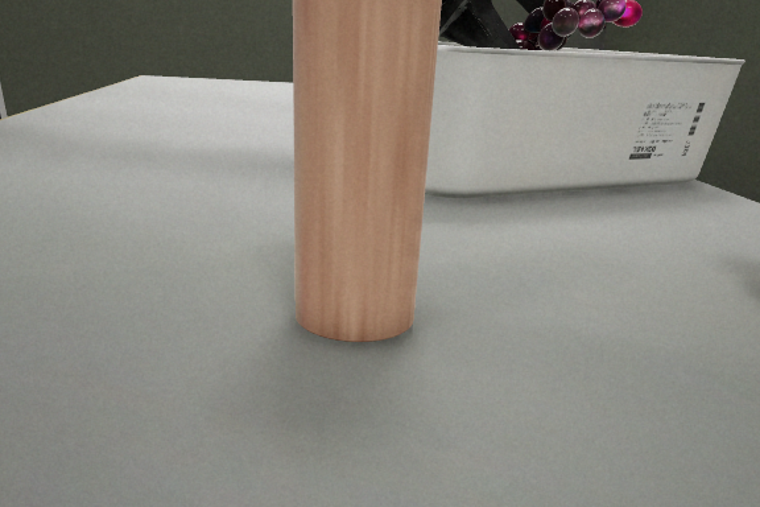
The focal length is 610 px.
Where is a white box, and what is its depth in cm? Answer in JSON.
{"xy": [628, 123], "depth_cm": 42.2}
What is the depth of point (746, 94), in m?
1.37
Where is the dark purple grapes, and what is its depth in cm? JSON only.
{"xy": [560, 11], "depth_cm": 43.2}
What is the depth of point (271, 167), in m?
0.46
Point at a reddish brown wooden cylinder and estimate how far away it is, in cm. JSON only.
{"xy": [368, 198], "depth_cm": 18.5}
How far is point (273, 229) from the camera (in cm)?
31.8
